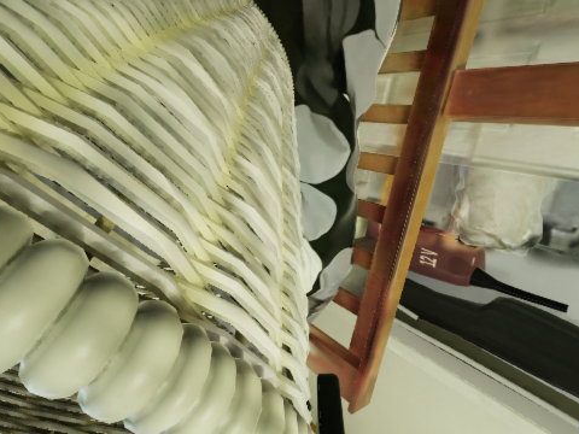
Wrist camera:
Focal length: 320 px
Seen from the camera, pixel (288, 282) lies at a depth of 0.090 metres.
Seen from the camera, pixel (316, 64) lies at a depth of 0.462 metres.
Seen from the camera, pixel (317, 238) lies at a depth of 0.558 metres.
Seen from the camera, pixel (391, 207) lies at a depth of 0.616 metres.
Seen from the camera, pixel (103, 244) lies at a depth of 0.039 metres.
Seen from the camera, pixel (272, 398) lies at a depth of 0.047 metres.
